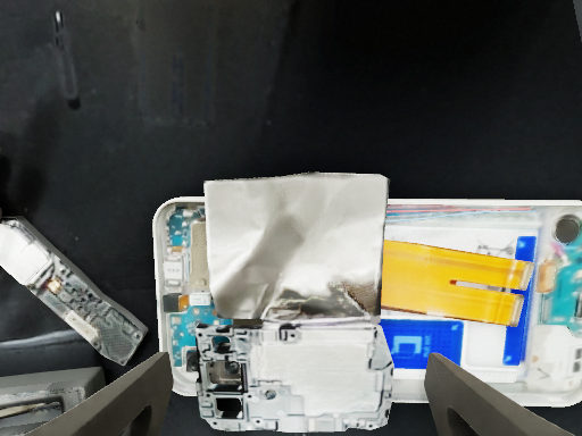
The distance between the lens and the grey board shield near x=326, y=345 is 0.11 m.
The 3D distance between the small speaker module near x=72, y=282 and the grey board shield near x=326, y=345 comes to 0.10 m.
From the lens, the small speaker module near x=72, y=282 is about 0.12 m away.
